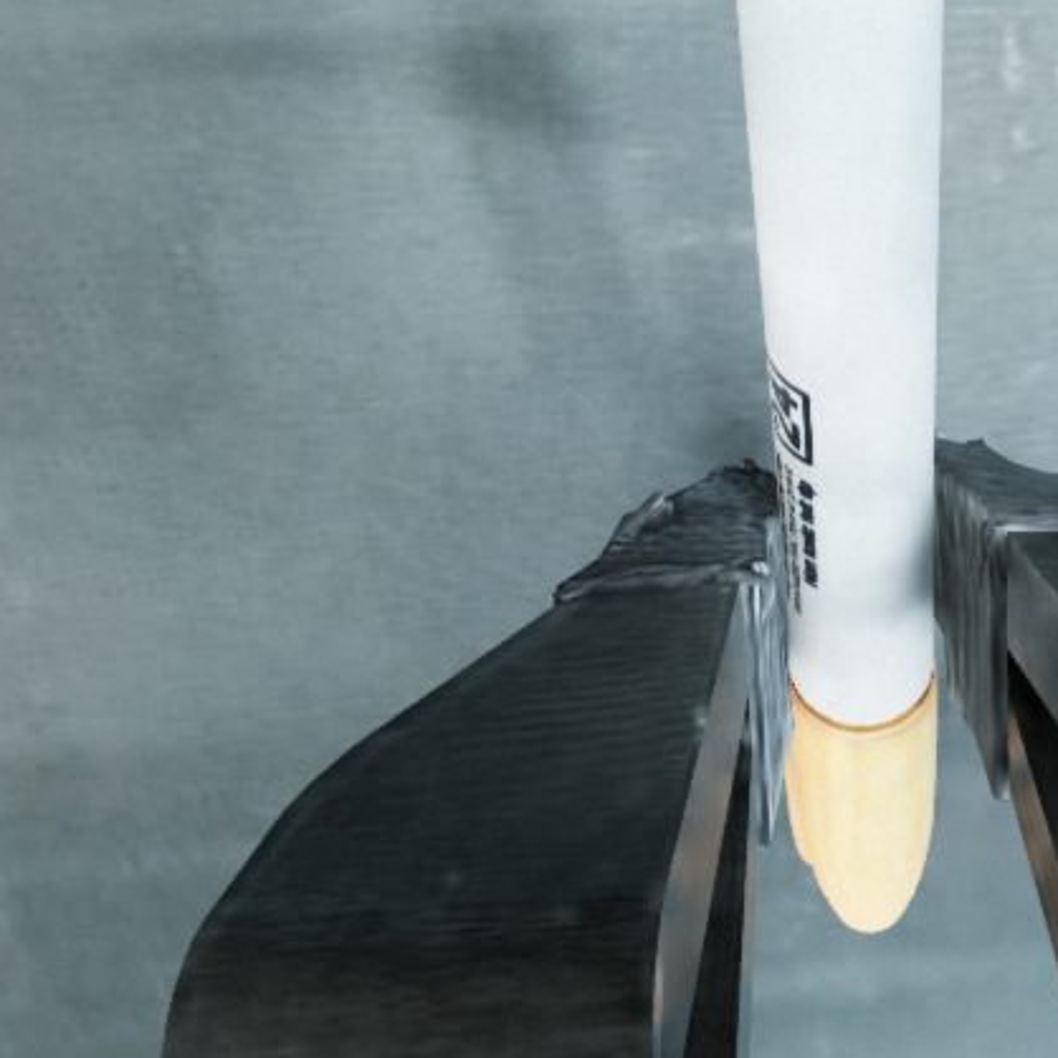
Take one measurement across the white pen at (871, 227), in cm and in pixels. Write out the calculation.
Physical span: about 1.1 cm
Edge pixels: (757, 227), (939, 227)
Span in the image = 939 - 757 = 182 px
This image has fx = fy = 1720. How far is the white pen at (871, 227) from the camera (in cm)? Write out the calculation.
Distance = focal length * physical span / span in the image = 1720 * 1.1 / 182 = 10.4 cm
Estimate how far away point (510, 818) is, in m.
0.080
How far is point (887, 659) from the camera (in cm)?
13.7
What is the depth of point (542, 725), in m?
0.091
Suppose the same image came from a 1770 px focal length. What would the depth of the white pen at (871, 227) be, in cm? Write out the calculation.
Distance = focal length * physical span / span in the image = 1770 * 1.1 / 182 = 10.7 cm
